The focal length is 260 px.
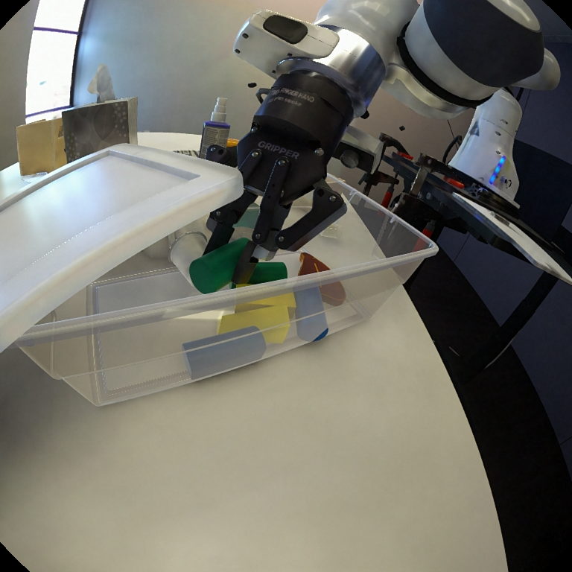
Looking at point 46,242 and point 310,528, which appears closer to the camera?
point 46,242

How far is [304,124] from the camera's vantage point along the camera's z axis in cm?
16.2

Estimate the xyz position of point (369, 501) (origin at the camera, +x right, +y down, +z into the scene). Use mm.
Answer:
(61, 157, 141)

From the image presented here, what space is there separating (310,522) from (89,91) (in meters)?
0.558

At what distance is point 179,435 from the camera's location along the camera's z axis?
155 mm

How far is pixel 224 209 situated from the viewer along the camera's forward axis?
20.6 cm

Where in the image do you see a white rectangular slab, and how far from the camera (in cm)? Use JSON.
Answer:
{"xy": [521, 246], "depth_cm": 24.2}

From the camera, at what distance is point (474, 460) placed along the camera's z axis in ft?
0.561

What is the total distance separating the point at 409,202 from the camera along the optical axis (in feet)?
1.402

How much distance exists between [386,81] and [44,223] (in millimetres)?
305

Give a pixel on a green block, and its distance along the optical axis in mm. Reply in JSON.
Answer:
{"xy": [215, 274], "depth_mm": 192}

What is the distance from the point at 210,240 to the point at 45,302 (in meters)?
0.154

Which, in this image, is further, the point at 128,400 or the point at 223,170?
the point at 128,400

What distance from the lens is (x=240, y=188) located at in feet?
0.458

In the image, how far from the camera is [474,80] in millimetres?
117

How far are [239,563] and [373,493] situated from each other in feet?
0.353

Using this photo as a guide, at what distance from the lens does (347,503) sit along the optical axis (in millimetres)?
139

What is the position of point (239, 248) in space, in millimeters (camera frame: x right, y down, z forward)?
(-39, -32, 220)

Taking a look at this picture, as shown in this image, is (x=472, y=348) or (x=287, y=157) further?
(x=472, y=348)

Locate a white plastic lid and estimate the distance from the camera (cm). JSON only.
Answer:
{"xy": [56, 234], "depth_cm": 9.9}
